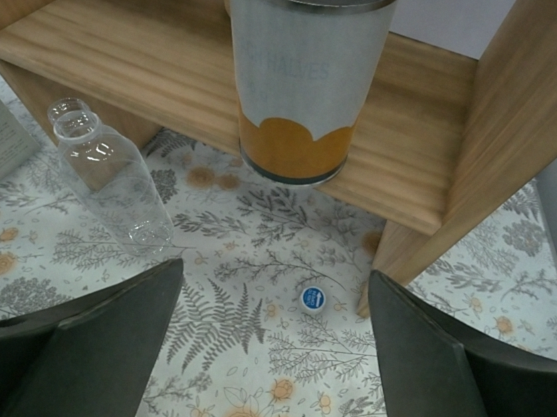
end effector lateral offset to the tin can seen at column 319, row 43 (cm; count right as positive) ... 1.6
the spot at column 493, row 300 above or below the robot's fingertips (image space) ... below
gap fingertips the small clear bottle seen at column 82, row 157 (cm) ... 19.6
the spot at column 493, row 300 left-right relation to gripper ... right
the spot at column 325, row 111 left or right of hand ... right
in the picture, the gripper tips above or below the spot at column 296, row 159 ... below
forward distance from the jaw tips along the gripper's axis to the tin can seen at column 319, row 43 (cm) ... 4.7
